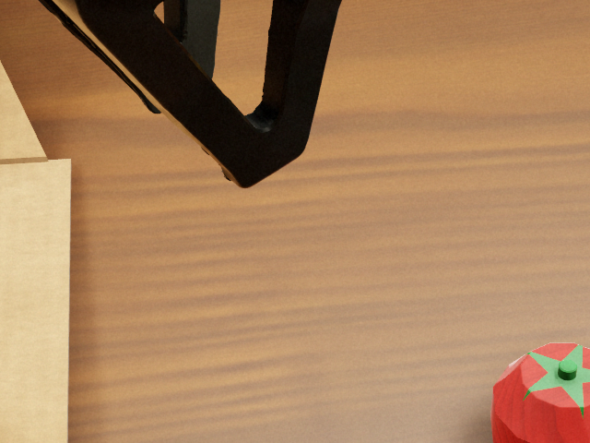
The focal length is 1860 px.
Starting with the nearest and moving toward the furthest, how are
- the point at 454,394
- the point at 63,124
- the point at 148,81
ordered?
the point at 148,81 < the point at 454,394 < the point at 63,124

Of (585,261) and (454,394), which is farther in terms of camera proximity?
(585,261)

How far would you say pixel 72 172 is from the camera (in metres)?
0.556

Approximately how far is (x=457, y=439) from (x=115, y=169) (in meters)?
0.146

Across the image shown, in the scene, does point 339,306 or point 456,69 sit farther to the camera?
point 456,69

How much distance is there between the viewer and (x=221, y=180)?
0.552 metres

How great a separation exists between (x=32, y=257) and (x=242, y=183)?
0.172 metres

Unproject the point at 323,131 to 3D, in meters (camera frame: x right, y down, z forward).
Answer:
(0.009, -0.028, 0.571)

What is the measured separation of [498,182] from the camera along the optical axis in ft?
1.808

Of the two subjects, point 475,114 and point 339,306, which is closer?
point 339,306

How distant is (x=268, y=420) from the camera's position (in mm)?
476

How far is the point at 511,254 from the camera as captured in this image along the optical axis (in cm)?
52.6

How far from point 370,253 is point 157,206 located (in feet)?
0.214

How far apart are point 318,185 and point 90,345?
92mm

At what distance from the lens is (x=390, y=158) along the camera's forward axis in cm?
56.0

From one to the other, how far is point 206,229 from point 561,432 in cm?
13.8

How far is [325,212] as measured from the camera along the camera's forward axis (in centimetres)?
54.0

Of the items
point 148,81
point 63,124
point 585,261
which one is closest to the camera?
point 148,81

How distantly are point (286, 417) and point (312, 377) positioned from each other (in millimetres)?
16

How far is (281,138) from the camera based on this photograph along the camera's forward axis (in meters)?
0.356

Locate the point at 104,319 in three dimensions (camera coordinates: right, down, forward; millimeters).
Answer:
(-52, 27, 506)

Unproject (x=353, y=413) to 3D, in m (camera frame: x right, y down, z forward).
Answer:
(0.015, 0.049, 0.478)

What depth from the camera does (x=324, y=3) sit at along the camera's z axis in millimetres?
338
